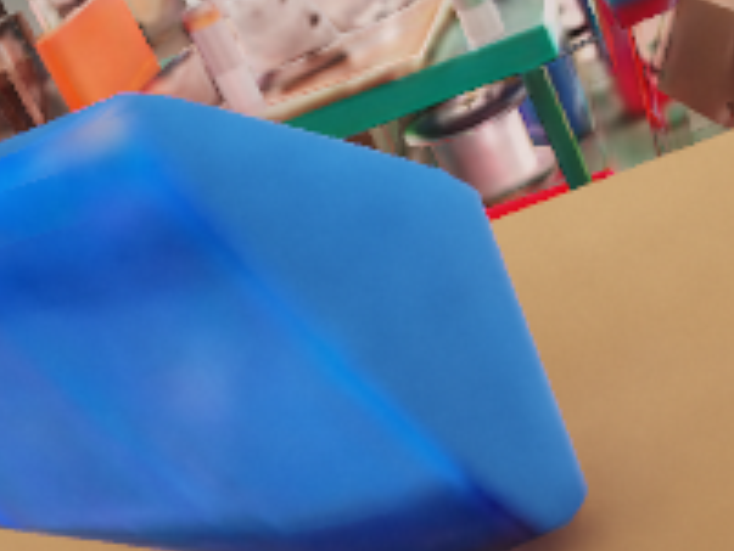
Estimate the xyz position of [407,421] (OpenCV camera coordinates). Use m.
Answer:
(0.008, 0.027, 0.265)

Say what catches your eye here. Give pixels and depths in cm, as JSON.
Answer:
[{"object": "blue bag", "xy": [403, 359], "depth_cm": 26.2}]

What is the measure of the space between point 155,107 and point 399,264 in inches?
2.07

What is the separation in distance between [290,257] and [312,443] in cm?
3.5

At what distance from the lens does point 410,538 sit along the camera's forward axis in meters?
0.279

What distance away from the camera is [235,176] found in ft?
0.843

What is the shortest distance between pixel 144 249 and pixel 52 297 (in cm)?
1.8

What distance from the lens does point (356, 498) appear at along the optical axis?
0.271 metres

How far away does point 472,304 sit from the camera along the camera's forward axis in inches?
10.41

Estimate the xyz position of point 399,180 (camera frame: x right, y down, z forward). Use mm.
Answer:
(6, -18, 262)

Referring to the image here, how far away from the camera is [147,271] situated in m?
0.257

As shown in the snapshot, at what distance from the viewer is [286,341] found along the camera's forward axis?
0.258 m

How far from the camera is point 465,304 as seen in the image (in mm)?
264

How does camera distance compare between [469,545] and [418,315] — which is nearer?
[418,315]

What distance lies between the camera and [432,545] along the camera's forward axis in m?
0.280
